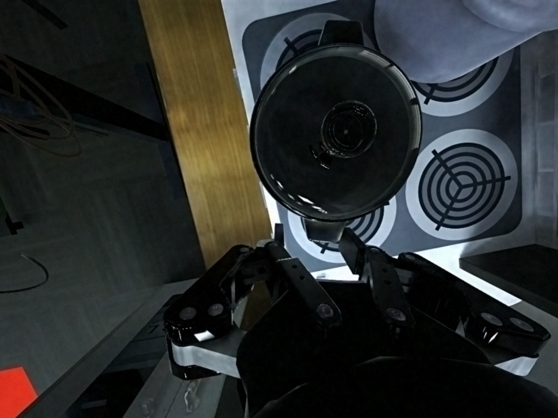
Operator: What left-right shift would put the TCP in line with the point at (343,24)? Use mm.
Robot: 17 mm to the right
Operator: In this wrist-cam shot, is the point at (427,33) on the left or the right side of the fingers?
Robot: Right
Operator: What is the vertical displacement of the point at (343,24) from the gripper axis in the gripper's own frame? Use mm.
Robot: 154 mm up
Operator: What advance is still needed to bring the fingertips level with the point at (427,33)? Use mm.
Robot: 11 mm
Operator: Need the vertical delta between the gripper's pointing axis and the point at (427,33) in tool coordinates. Use mm.
Robot: 150 mm up
